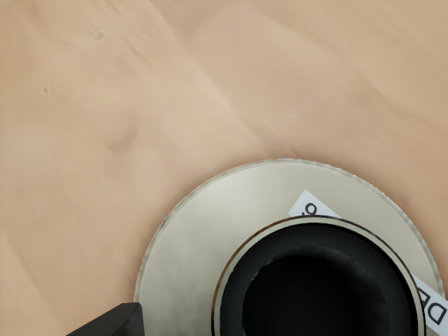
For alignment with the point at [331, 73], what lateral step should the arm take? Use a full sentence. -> The horizontal offset in the image from the tool tip to the point at [331, 73] is 22 mm right.
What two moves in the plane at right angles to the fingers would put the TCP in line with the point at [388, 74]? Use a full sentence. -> Getting the TCP in line with the point at [388, 74] takes 43 mm right and 50 mm up.
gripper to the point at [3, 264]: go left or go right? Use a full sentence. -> With the gripper as reference, the point at [3, 264] sits to the left.
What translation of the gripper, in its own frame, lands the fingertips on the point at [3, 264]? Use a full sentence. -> Measured from the fingertips in the end effector's frame, the point at [3, 264] lies 96 mm left, 15 mm down and 68 mm forward.
